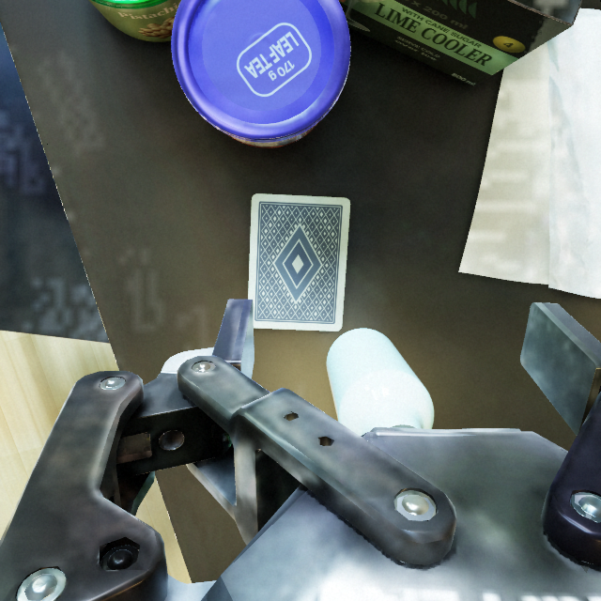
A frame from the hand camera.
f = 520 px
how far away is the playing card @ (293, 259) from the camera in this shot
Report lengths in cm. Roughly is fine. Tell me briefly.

About 34 centimetres from the camera.

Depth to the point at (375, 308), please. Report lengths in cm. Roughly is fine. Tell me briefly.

About 35 centimetres from the camera.

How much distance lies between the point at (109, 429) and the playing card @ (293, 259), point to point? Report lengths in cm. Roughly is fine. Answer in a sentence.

It comes to 25 centimetres.

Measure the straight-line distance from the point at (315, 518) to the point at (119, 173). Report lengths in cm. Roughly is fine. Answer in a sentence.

That's roughly 30 centimetres.

